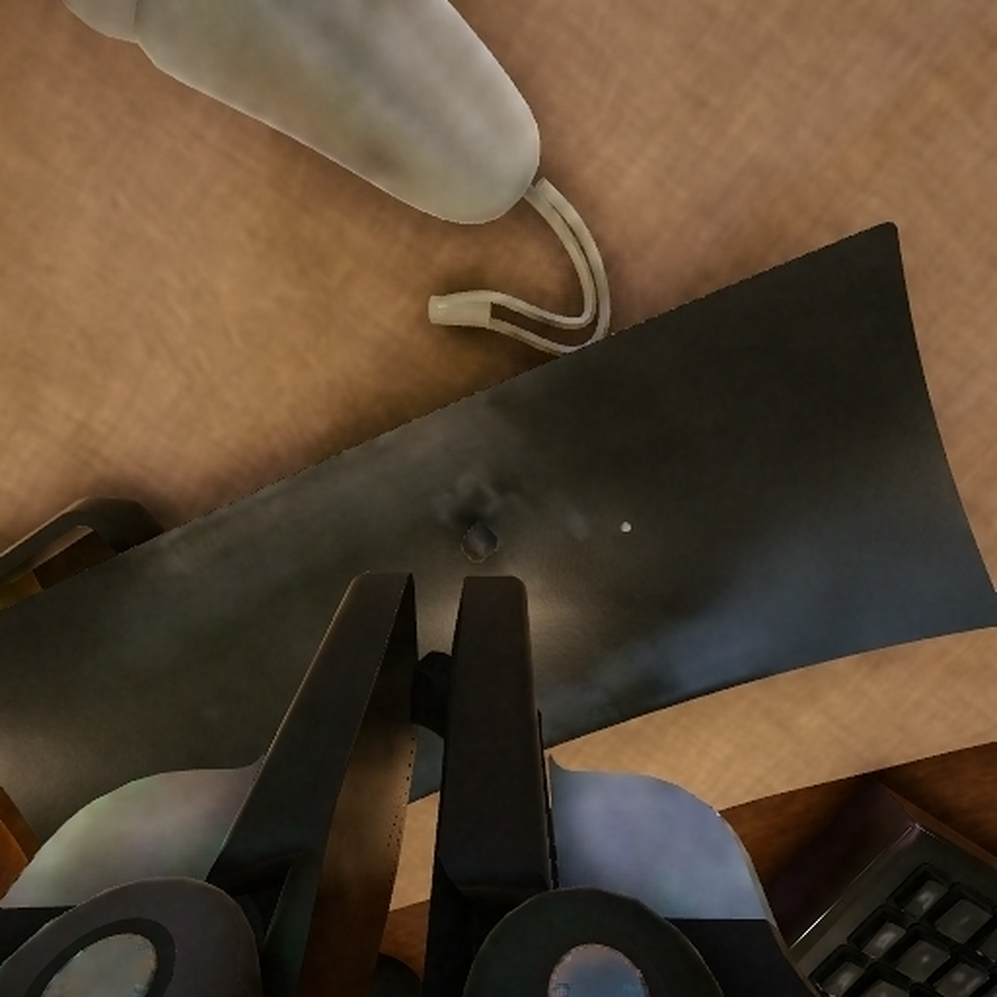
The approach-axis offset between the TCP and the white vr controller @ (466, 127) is 8.9 cm.
